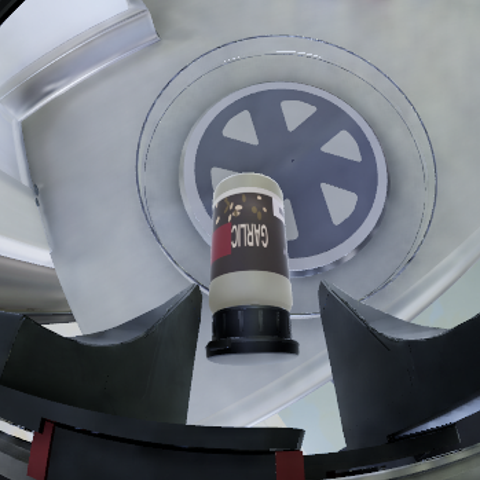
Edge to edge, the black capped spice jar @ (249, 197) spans 3.7 centimeters.
